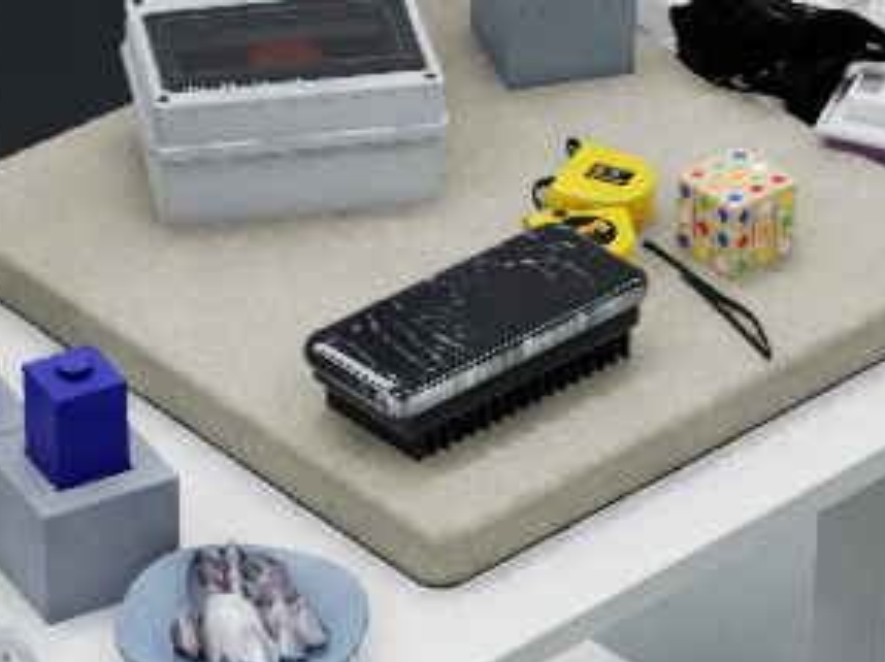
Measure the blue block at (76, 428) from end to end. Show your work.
Real size ≈ 8.2 cm
Opposite edges: (72, 350), (79, 485)
Size in the image = √((79 - 72)² + (485 - 350)²) = 135 px
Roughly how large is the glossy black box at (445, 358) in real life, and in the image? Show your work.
Real size ≈ 21.0 cm
Opposite edges: (340, 411), (634, 264)
Size in the image = √((634 - 340)² + (411 - 264)²) = 329 px
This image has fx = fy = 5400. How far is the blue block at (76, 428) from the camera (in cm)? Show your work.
Distance from the camera = focal length × real size / size in the image = 5400 × 8.2 / 135 = 328.0 cm
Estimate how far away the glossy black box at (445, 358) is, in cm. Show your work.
Distance from the camera = focal length × real size / size in the image = 5400 × 21.0 / 329 = 344.7 cm
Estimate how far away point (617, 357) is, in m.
3.427
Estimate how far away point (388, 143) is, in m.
3.539
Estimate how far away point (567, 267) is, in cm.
339.9
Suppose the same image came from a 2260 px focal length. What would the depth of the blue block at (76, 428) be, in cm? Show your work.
Distance from the camera = focal length × real size / size in the image = 2260 × 8.2 / 135 = 137.3 cm
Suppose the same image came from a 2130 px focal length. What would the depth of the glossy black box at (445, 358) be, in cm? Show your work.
Distance from the camera = focal length × real size / size in the image = 2130 × 21.0 / 329 = 136.0 cm
